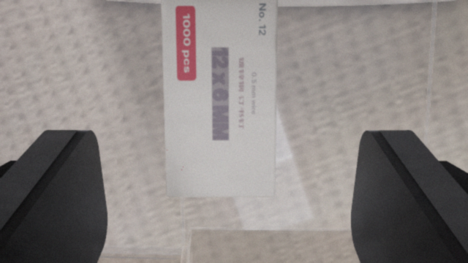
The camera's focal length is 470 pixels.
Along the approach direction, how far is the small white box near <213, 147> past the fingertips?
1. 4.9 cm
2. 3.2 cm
1. 4.9 cm
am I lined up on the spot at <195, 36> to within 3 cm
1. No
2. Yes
2. Yes
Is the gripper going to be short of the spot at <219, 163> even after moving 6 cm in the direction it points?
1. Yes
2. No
2. No
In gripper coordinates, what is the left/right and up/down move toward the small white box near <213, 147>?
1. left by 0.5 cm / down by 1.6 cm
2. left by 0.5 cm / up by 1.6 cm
1. left by 0.5 cm / down by 1.6 cm
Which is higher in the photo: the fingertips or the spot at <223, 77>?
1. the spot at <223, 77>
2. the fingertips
1. the spot at <223, 77>
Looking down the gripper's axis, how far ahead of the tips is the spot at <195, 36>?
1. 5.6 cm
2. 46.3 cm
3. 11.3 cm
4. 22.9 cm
1. 5.6 cm
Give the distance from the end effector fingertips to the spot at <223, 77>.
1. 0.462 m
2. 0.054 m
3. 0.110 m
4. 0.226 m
2. 0.054 m
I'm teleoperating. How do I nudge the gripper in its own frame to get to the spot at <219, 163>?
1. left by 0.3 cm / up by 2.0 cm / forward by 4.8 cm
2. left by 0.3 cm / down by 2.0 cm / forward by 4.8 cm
2. left by 0.3 cm / down by 2.0 cm / forward by 4.8 cm
